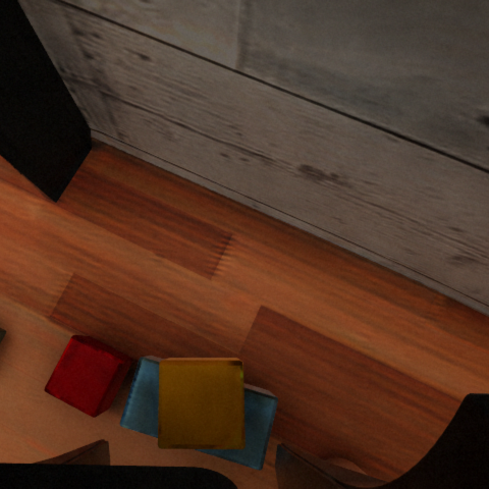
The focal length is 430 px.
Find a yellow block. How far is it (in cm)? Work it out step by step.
Pixel: (200, 411)
Opposite edges: (159, 403), (244, 403)
Size in the image = 244 − 159 = 85 px
Real size ≈ 2.9 cm
Distance from the camera = focal length × real size / size in the image = 430 × 2.9 / 85 = 14.7 cm
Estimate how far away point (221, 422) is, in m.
0.147
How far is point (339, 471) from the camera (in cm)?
10.4
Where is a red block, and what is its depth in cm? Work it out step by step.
Pixel: (91, 384)
Opposite edges: (72, 406), (104, 343)
Size in the image = √((104 − 72)² + (406 − 343)²) = 71 px
Real size ≈ 3.6 cm
Distance from the camera = focal length × real size / size in the image = 430 × 3.6 / 71 = 21.8 cm
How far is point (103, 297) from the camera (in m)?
0.247
